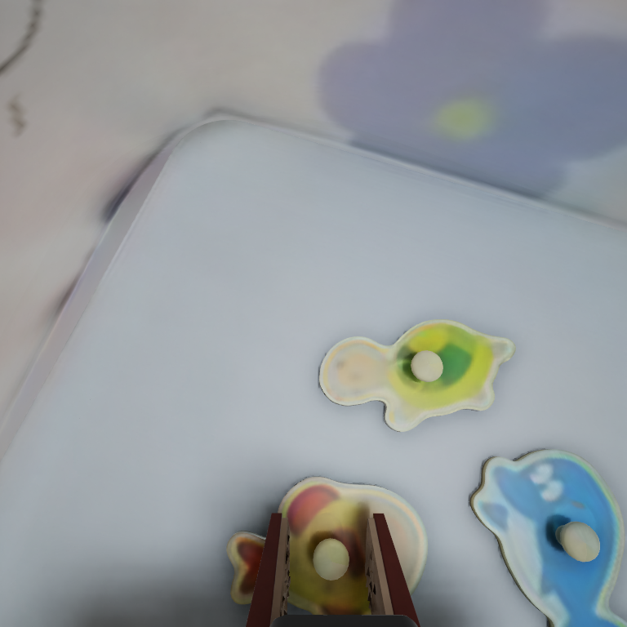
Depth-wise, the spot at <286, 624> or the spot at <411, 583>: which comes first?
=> spot at <286, 624>
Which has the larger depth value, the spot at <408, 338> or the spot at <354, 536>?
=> spot at <408, 338>
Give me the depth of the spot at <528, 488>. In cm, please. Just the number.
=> 15.2
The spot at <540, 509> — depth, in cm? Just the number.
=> 15.0
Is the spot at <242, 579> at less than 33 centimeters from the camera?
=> Yes
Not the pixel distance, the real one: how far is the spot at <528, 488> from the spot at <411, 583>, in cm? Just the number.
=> 5.6
